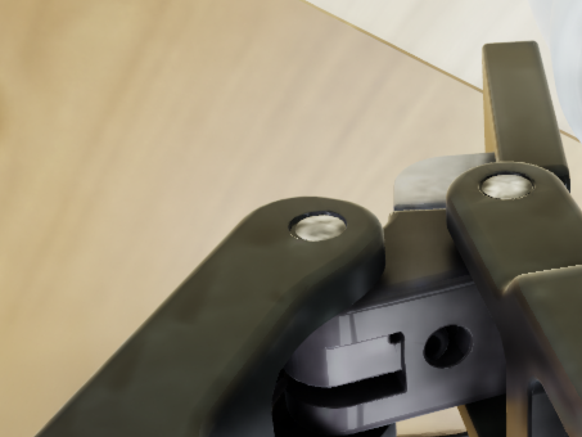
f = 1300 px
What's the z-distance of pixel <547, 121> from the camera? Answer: It's about 14.4 centimetres away.
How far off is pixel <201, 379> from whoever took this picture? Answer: Close to 10.4 centimetres.
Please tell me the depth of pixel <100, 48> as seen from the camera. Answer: Looks like 42.4 centimetres.
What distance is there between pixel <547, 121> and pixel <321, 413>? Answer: 4.3 centimetres
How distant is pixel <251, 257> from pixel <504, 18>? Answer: Estimated: 19.9 centimetres.
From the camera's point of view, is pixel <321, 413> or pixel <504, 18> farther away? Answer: I think pixel <504, 18>.
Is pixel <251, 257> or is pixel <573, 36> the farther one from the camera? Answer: The more distant is pixel <573, 36>.
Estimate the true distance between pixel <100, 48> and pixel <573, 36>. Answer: Around 26.0 centimetres, point to point.
